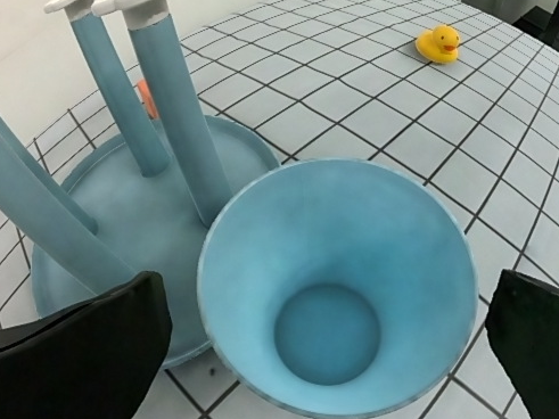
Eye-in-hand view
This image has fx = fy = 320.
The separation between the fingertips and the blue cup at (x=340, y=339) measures 6.6 centimeters.
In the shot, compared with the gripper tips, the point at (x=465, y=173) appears higher.
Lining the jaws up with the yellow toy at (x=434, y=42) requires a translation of 10.7 centimeters to the right and 14.2 centimeters up.
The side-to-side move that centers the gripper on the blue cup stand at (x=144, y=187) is 12.4 centimeters to the left.
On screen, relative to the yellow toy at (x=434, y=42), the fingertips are lower.
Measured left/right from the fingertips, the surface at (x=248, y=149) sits 5.4 centimeters to the left.
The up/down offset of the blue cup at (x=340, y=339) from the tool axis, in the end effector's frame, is 4.9 centimeters down.
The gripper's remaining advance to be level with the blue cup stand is 11.4 centimeters.
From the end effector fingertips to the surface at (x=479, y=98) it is 26.8 centimeters.
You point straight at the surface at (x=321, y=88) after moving 0.4 centimeters to the left and 8.1 centimeters up.
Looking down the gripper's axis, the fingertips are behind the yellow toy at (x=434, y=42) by 23.7 centimeters.
